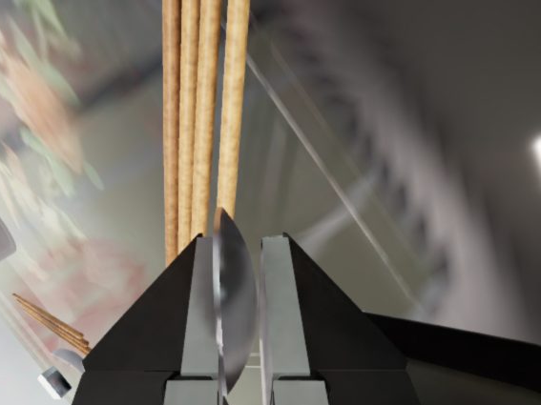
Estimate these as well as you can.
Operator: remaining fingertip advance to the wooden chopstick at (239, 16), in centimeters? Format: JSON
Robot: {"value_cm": 4.4}
